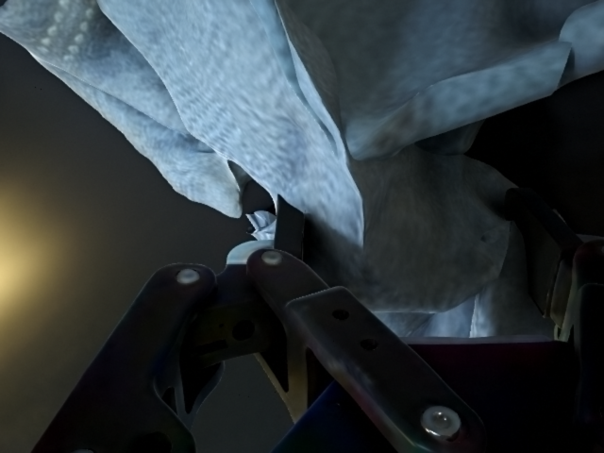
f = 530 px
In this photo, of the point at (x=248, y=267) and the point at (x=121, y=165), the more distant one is the point at (x=121, y=165).
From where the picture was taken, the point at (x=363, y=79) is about 12.8 cm away.
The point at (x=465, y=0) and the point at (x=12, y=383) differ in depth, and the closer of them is the point at (x=465, y=0).
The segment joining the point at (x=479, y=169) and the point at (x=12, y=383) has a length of 31.4 cm.
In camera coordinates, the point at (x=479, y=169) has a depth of 17.0 cm.
